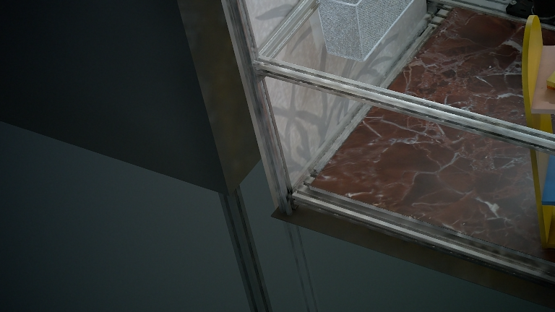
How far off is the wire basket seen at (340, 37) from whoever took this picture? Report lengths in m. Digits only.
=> 4.35
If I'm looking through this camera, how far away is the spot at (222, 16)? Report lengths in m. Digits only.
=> 4.28
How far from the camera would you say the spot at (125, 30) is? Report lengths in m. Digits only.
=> 4.29
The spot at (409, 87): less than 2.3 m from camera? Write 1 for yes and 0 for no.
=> 0
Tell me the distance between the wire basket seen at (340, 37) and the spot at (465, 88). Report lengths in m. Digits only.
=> 0.37
